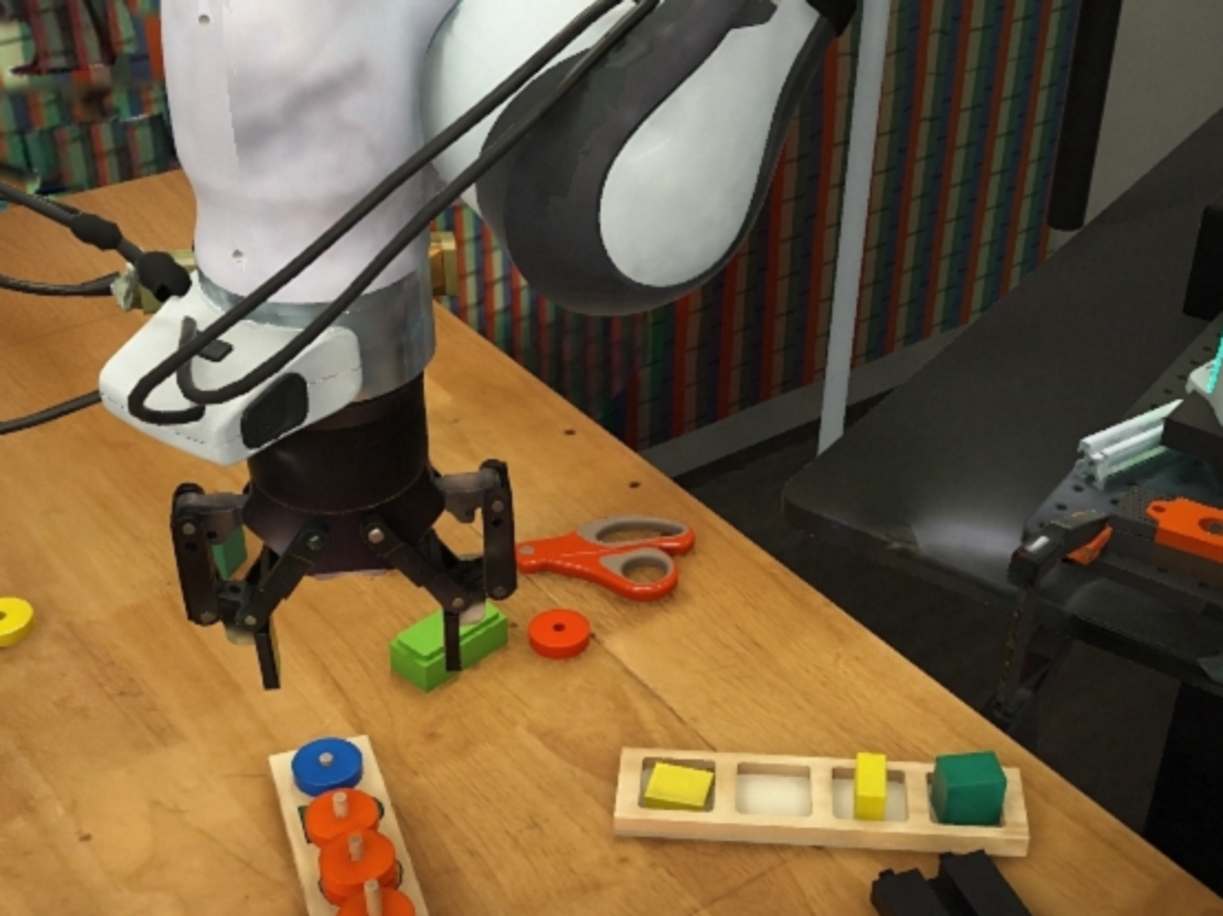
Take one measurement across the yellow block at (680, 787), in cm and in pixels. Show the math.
True size ≈ 3.4 cm
Opposite edges: (647, 786), (712, 789)
Apparent size = sqrt((712 - 647)^2 + (789 - 786)^2) = 65 px
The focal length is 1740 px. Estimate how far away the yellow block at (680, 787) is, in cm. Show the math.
Distance from the camera = focal length * true size / apparent size = 1740 * 3.4 / 65 = 91.0 cm
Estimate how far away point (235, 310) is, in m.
0.56
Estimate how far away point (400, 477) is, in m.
0.70
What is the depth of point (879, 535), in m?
1.06
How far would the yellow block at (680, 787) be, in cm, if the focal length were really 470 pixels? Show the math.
Distance from the camera = focal length * true size / apparent size = 470 * 3.4 / 65 = 24.6 cm
